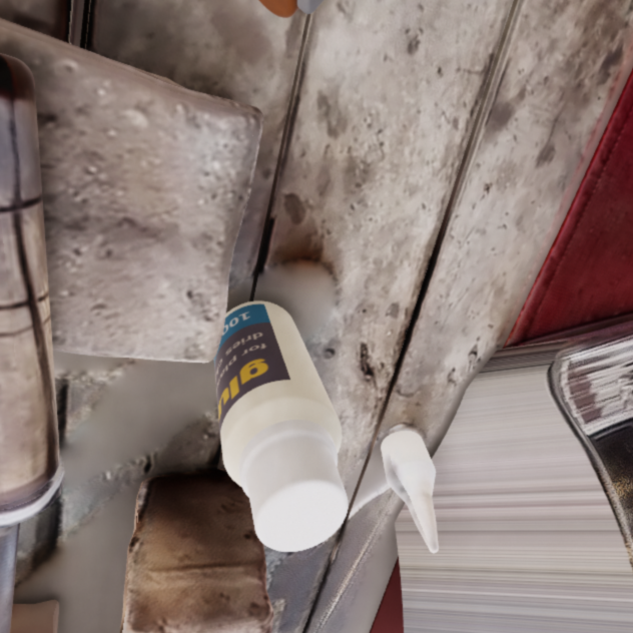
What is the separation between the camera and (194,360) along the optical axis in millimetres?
203

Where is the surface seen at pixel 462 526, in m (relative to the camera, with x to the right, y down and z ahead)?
(0.101, 0.145, 0.317)

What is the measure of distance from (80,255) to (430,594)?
1.039ft

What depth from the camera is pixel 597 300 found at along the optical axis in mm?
339

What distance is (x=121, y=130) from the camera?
166 millimetres

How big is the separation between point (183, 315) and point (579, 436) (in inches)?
8.98

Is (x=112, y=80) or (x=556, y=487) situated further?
(x=556, y=487)

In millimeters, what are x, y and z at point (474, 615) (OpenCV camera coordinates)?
(104, 197, 299)

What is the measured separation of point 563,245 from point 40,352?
0.990ft

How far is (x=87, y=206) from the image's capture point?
17.1 centimetres

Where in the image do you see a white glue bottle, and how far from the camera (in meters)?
[253,382], 0.194 meters

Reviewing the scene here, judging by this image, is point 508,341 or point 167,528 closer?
point 167,528

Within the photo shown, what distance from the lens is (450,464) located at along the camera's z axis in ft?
1.097

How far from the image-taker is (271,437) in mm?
169

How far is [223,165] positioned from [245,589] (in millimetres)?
193

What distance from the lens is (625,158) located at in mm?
300

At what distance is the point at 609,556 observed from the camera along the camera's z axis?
0.240 metres

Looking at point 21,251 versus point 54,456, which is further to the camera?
point 54,456
